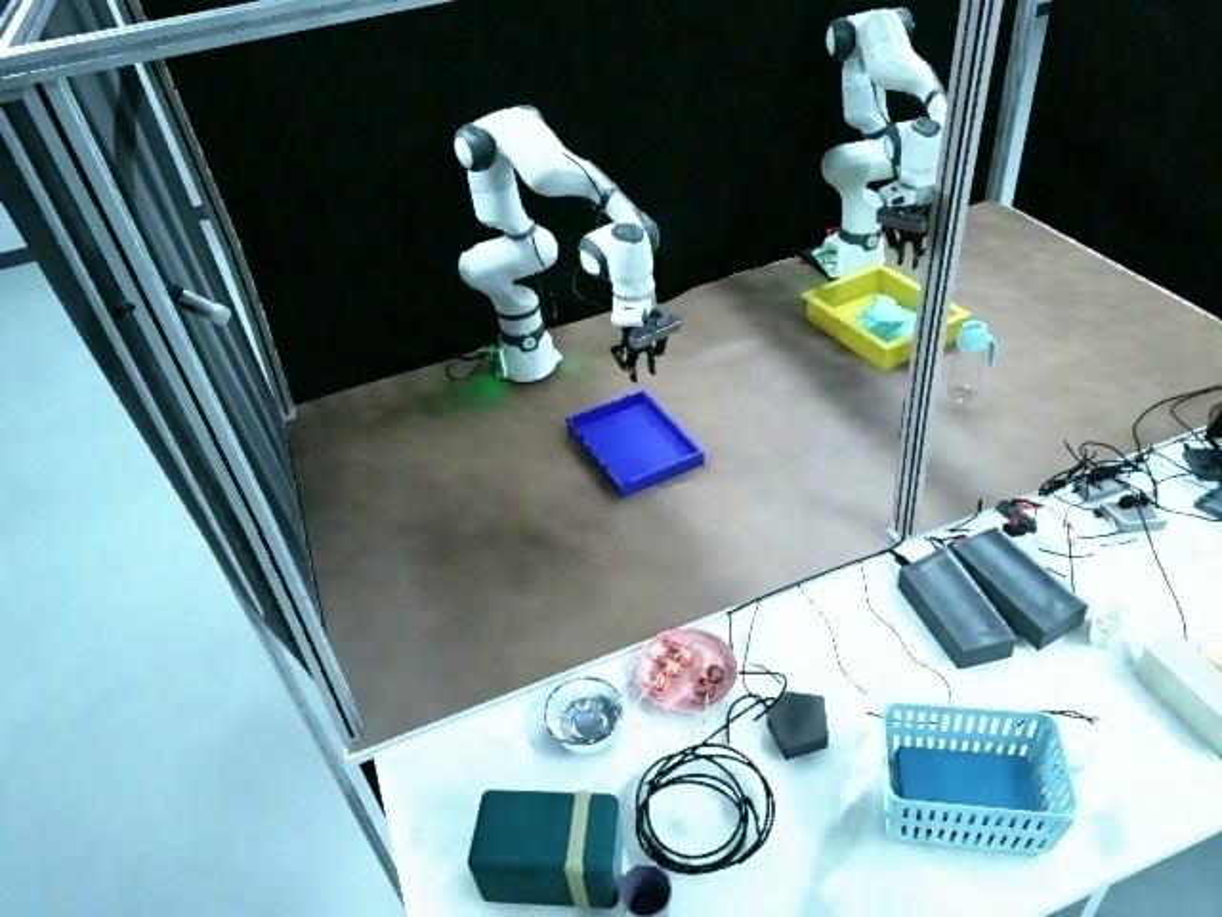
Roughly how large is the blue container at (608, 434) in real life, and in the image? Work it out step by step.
True size ≈ 23.5 cm
Edge pixels: (590, 460), (677, 424)
Size in pixels = √((677 - 590)² + (460 - 424)²) = 94 px
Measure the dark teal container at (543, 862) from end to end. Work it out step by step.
True size ≈ 22.9 cm
Edge pixels: (471, 843), (622, 852)
Size in pixels = √((622 - 471)² + (852 - 843)²) = 151 px
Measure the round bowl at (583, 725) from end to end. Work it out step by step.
True size ≈ 14.2 cm
Edge pixels: (544, 714), (621, 714)
Size in pixels = 621 - 544 = 77 px
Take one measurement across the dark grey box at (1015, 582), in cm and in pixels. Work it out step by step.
True size ≈ 25.2 cm
Edge pixels: (968, 537), (1067, 632)
Size in pixels = √((1067 - 968)² + (632 - 537)²) = 137 px
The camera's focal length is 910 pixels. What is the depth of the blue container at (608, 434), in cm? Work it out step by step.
Distance from the camera = focal length · true size / size in pixels = 910 · 23.5 / 94 = 227.5 cm
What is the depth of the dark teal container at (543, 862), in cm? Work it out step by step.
Distance from the camera = focal length · true size / size in pixels = 910 · 22.9 / 151 = 138.0 cm
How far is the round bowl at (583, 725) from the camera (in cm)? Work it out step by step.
Distance from the camera = focal length · true size / size in pixels = 910 · 14.2 / 77 = 167.8 cm
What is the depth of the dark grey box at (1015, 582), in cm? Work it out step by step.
Distance from the camera = focal length · true size / size in pixels = 910 · 25.2 / 137 = 167.4 cm
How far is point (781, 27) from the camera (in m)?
2.443
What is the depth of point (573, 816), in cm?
139.0
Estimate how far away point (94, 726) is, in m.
2.648
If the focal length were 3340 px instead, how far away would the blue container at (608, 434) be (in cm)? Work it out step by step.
Distance from the camera = focal length · true size / size in pixels = 3340 · 23.5 / 94 = 835.0 cm
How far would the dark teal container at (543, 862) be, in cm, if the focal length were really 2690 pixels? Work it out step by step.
Distance from the camera = focal length · true size / size in pixels = 2690 · 22.9 / 151 = 408.0 cm
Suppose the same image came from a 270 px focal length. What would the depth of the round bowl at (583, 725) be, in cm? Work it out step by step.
Distance from the camera = focal length · true size / size in pixels = 270 · 14.2 / 77 = 49.8 cm
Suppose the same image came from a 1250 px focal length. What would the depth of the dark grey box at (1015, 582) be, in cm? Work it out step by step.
Distance from the camera = focal length · true size / size in pixels = 1250 · 25.2 / 137 = 229.9 cm
